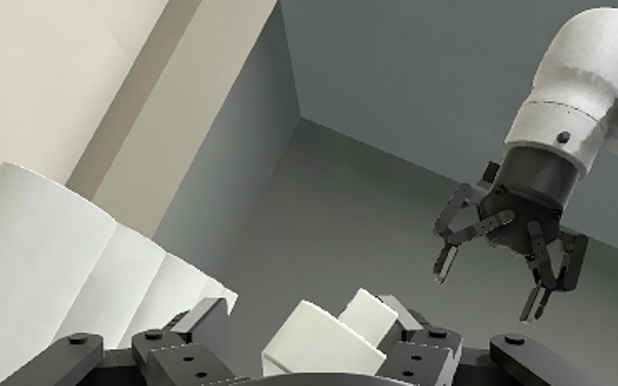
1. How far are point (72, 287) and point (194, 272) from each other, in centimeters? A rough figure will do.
31 cm
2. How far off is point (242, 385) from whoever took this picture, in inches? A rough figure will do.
3 in
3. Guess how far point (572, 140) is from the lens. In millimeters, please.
602 mm
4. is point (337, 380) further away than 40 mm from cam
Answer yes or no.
yes
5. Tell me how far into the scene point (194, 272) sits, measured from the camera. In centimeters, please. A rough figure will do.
64 cm
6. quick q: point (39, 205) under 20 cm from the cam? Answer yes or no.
no
